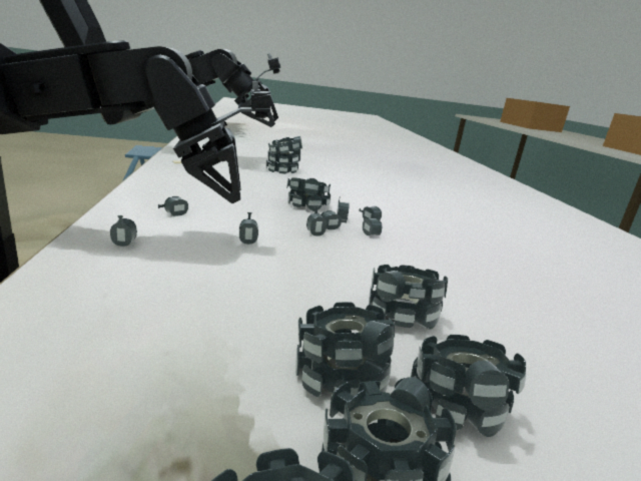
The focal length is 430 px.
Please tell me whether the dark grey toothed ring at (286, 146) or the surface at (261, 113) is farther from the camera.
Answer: The dark grey toothed ring at (286, 146).
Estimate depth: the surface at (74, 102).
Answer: Around 52.1 cm.
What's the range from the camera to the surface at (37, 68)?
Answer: Around 50.9 cm.
